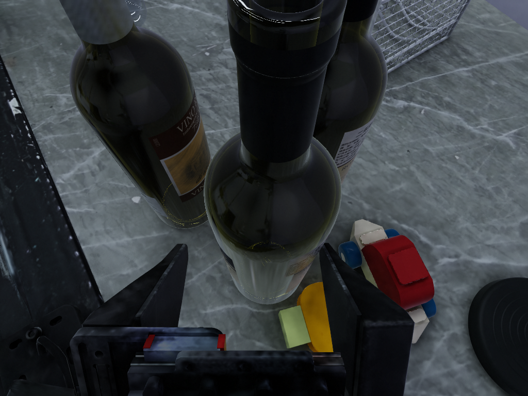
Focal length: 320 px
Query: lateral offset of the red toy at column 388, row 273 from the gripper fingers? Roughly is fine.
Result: 11 cm right
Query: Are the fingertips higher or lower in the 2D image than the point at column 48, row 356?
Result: Higher
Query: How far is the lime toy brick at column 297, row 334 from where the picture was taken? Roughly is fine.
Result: 29 cm
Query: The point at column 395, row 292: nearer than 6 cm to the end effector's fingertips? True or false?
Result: False
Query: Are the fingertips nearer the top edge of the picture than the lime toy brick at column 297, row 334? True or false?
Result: True
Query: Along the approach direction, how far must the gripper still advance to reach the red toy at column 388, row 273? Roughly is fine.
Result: 6 cm
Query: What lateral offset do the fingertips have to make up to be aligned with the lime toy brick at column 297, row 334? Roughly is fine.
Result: 4 cm right
